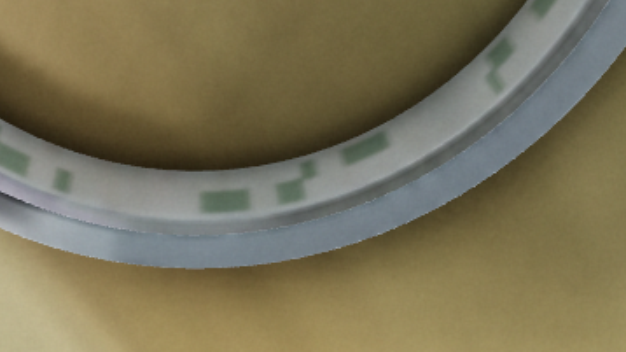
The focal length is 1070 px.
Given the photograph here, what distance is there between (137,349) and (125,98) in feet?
0.110

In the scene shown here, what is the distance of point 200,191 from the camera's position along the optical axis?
0.378 feet

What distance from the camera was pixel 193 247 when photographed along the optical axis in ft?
0.365

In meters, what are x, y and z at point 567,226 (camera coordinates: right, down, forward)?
(0.029, 0.006, 0.129)

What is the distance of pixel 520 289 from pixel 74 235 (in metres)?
0.055

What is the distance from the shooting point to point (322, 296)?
0.427 ft

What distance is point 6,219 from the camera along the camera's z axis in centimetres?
10.8

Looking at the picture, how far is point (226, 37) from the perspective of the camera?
0.114 meters

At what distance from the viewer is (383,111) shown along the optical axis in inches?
4.72

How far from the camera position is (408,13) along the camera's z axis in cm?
11.5

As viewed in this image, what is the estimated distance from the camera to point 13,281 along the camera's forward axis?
0.125 metres

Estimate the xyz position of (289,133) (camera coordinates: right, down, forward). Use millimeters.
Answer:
(-3, -5, 120)
